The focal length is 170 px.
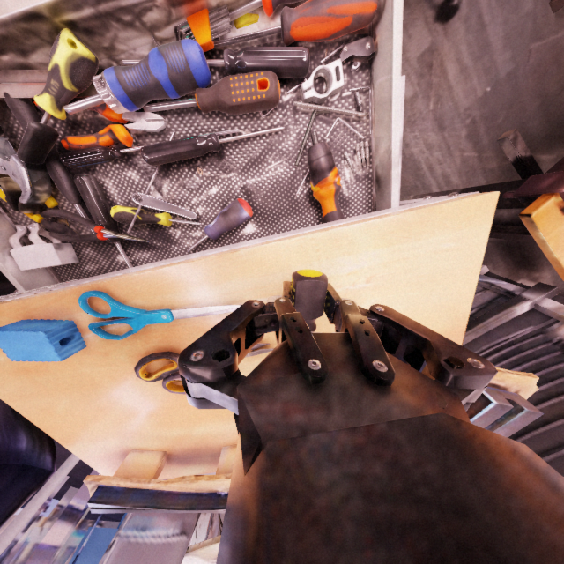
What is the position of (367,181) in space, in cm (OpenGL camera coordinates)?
(13.4, 15.9, -26.2)

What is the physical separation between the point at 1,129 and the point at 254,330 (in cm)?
42.7

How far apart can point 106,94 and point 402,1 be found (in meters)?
0.332

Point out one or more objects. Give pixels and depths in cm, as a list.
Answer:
- black screwdriver [199,149]: 22.5 cm
- blue-handled screwdriver [117,89]: 18.9 cm

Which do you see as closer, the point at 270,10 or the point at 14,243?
the point at 270,10

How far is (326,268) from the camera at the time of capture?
0.189 m

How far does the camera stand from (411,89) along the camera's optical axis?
782 mm

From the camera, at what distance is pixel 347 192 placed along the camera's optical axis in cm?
26.7

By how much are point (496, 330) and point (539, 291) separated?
130mm

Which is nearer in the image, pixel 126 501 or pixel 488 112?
pixel 126 501

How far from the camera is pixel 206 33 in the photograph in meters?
0.189

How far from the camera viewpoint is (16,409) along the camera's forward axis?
0.274 meters

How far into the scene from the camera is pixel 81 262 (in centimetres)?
30.3

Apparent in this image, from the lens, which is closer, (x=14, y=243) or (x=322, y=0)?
(x=322, y=0)

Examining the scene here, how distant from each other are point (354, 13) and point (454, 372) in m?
0.346

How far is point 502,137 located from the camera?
1.692 ft

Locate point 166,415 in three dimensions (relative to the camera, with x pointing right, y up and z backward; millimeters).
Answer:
(-200, -230, -285)

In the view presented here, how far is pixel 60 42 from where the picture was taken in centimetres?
17.4
